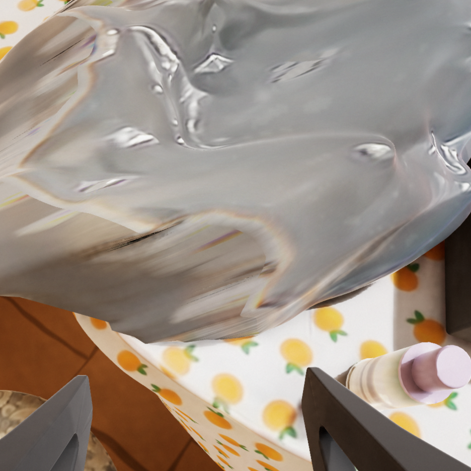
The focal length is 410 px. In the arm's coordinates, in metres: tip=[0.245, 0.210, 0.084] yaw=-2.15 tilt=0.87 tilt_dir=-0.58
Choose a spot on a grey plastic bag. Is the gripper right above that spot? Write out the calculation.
Grey plastic bag: at (277, 171)
Going straight down, the gripper lands at: (192, 417)
Gap right in the image: about 0.038 m
Gap up in the image: about 0.097 m
Image right, in the arm's axes = (cos(yaw), sin(yaw)) = (cos(-2.15), sin(-2.15)) = (-0.547, -0.837)
Image up, in the arm's axes = (-sin(yaw), cos(yaw)) = (0.837, -0.547)
Move = gap right * image right + gap up * image up = 0.038 * (-0.547, -0.837) + 0.097 * (0.837, -0.547) = (0.060, -0.085) m
Target = tip + move = (0.245, 0.210) + (0.060, -0.085) = (0.305, 0.125) m
Length of the move = sqrt(0.060^2 + (-0.085)^2) = 0.104 m
Lined up (within 0.02 m)? 0.104 >= 0.02, so no
